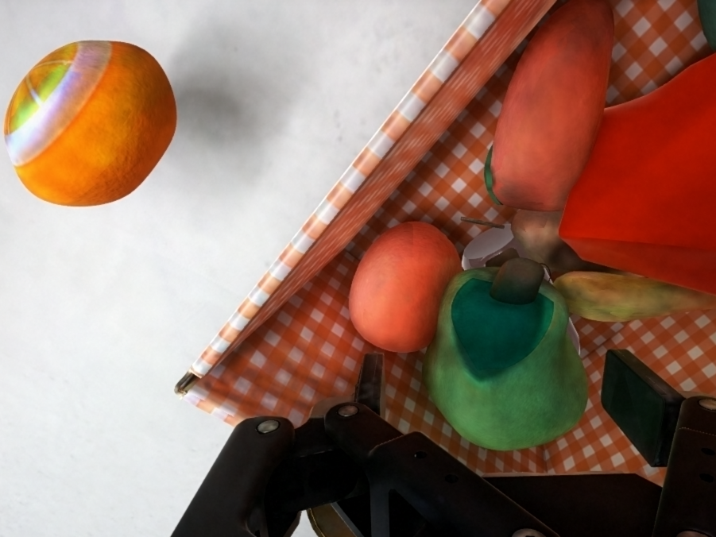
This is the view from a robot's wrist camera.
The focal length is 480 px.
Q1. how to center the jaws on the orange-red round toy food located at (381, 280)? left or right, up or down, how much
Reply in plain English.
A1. 3.9 centimeters left and 2.7 centimeters up to line up with the orange-red round toy food located at (381, 280).

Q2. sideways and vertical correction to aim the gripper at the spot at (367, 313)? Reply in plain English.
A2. 4.5 centimeters left and 1.3 centimeters up.

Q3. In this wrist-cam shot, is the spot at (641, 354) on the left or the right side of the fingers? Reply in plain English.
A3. Easy: right.

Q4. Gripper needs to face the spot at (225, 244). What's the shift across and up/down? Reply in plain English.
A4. Adjust 11.6 centimeters left and 3.1 centimeters up.

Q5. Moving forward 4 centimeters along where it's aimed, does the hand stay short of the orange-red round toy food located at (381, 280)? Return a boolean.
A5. False

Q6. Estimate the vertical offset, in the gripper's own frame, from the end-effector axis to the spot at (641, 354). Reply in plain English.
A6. The gripper's vertical error to the spot at (641, 354), expressed in its own frame, is 1.7 centimeters down.

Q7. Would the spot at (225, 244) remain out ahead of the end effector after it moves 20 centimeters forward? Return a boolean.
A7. False

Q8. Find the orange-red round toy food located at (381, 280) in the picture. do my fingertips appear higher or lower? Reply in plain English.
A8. The fingertips are lower in the picture.

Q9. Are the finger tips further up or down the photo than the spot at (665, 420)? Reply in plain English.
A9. In the photo, the finger tips appear further up.

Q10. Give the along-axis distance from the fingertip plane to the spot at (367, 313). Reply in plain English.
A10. Close to 2.0 centimeters.

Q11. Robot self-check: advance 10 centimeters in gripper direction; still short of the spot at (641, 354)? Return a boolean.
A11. False

